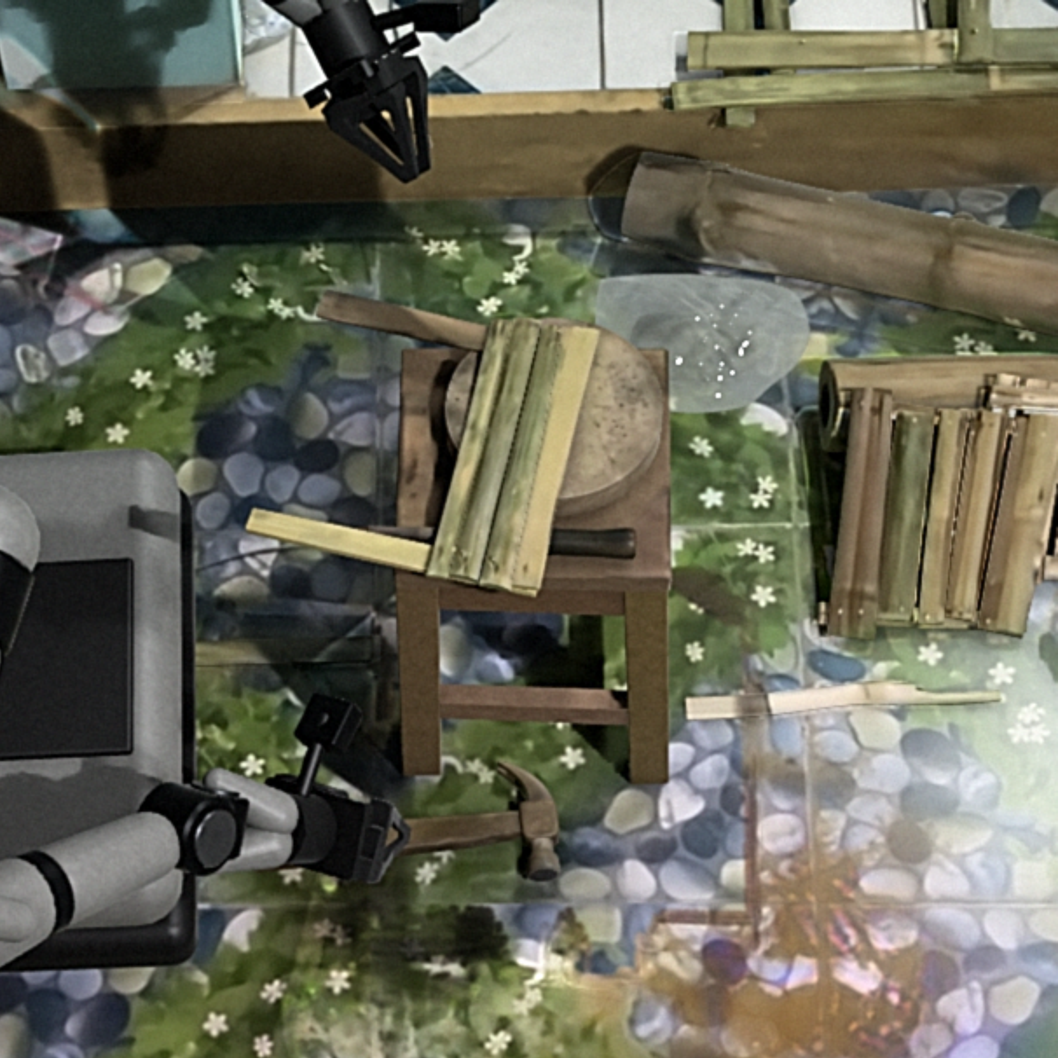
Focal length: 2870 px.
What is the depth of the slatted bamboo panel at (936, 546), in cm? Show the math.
Real size ≈ 20.6 cm
Opposite edges: (924, 628), (957, 410)
Size in pixels = √((957 - 924)² + (628 - 410)²) = 220 px
Depth = focal length · real size / size in pixels = 2870 · 20.6 / 220 = 268.7 cm
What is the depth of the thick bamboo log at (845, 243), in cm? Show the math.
Real size ≈ 8.8 cm
Opposite edges: (837, 286), (856, 195)
Size in pixels = √((856 - 837)² + (286 - 195)²) = 93 px
Depth = focal length · real size / size in pixels = 2870 · 8.8 / 93 = 271.6 cm
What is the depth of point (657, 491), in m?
2.362
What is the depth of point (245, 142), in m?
2.888
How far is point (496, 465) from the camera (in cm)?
234.3
